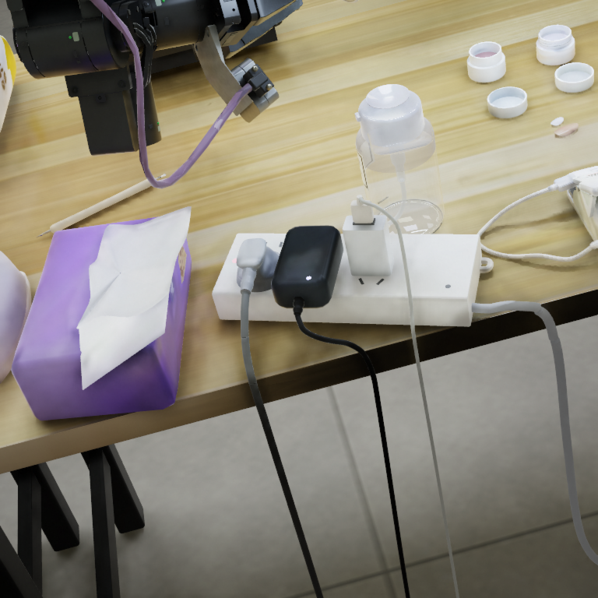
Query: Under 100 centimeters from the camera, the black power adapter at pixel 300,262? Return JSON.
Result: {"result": true}
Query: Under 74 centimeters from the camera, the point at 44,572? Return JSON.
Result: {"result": false}
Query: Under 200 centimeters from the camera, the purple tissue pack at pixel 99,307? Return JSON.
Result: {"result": true}
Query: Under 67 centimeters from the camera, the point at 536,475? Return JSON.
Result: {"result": false}
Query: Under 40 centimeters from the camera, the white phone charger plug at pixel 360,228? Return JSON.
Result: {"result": false}
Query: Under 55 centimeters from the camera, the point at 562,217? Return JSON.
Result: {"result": false}
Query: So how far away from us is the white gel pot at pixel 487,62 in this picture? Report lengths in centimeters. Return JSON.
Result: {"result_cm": 98.4}
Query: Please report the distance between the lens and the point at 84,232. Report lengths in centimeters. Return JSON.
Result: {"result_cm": 84.2}
